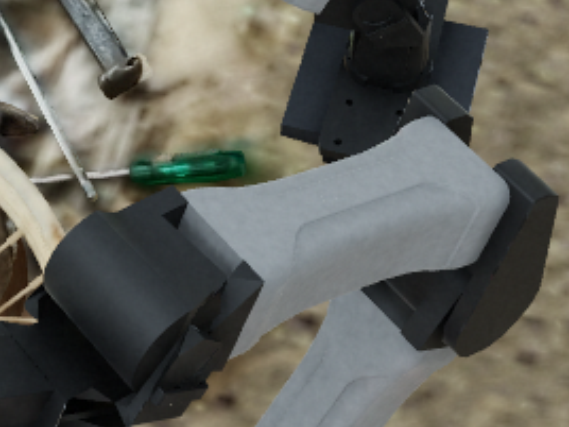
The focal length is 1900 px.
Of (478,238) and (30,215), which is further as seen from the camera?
(30,215)

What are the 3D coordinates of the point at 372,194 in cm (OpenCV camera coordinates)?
(4.2, -0.9, 90.4)

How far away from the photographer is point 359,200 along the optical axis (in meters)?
0.896

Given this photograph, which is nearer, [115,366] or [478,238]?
[115,366]

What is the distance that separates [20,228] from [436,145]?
45.8 cm

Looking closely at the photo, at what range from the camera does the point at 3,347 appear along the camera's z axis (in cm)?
80.3

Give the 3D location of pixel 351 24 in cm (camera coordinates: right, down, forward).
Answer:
(5.0, -14.1, 142.0)

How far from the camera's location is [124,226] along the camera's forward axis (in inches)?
32.58

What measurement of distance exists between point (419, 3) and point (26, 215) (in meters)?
0.351

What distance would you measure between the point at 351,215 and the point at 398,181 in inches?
1.64

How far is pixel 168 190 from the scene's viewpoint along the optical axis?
2.793ft

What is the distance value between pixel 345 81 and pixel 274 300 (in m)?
0.665

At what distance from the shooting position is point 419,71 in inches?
58.61

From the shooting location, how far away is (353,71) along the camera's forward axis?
1.491 meters

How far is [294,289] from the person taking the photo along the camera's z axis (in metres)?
0.869

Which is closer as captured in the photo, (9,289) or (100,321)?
(100,321)

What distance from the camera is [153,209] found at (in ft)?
2.761
